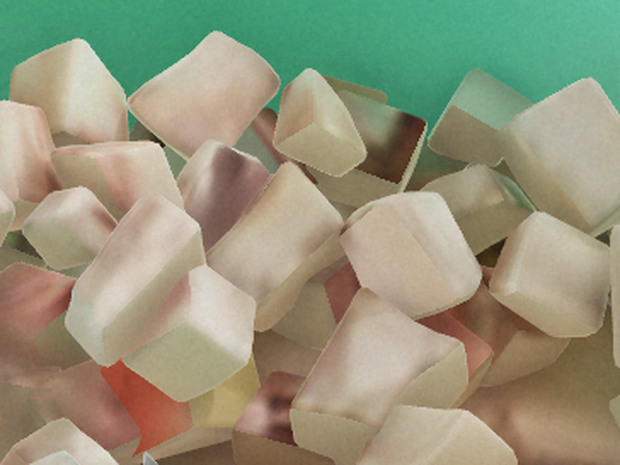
Say the depth of the off-white cube at <566, 155>. [cm]
~21.1 centimetres
What distance separates point <355, 0> from the camera (cm)?
~26.6 centimetres
Let me know how far beyond point <206, 154> point <346, 41> sits along the viewing direction. [cm]
~4.9 centimetres
Tell me the distance between point <338, 239> and the off-white cube at <566, 155>. [cm]
~4.8 centimetres
What's the z-distance of point <338, 239> from the camera (cm)?
~22.0 centimetres
Find the distance between point <206, 154> and point <46, 212>. [cm]
~3.9 centimetres
